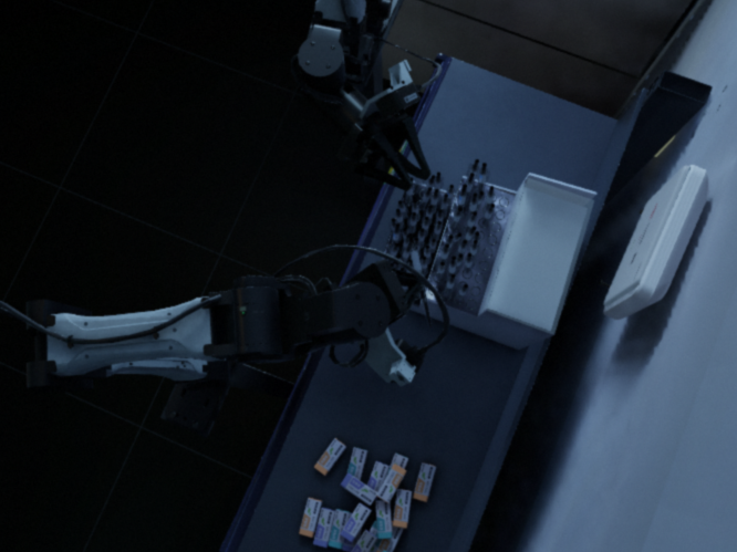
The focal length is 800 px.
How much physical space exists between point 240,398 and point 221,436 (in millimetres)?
129

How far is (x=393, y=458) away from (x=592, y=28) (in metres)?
1.149

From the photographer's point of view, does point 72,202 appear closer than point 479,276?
No

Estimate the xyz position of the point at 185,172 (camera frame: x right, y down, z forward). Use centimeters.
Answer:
(-60.9, -34.6, 262.3)

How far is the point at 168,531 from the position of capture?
241.5 centimetres

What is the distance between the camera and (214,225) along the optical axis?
2587 mm

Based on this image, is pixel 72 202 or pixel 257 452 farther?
pixel 72 202

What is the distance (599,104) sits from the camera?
219.7 cm

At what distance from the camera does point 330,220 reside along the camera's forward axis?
2578 mm

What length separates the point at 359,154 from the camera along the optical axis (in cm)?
103.6

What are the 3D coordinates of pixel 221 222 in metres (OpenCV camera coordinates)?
(-0.480, -0.174, 2.588)

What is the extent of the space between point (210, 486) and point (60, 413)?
21.21 inches

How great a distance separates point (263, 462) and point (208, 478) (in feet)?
4.283

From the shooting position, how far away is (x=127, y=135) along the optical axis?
265.2 cm

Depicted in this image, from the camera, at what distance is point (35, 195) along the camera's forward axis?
2624mm

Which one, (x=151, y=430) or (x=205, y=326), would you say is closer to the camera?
(x=205, y=326)

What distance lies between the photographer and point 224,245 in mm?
2574

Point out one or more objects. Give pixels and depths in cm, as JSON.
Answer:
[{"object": "long strip", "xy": [270, 458], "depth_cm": 122.3}, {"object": "white wall router", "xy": [653, 229], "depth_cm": 93.2}]
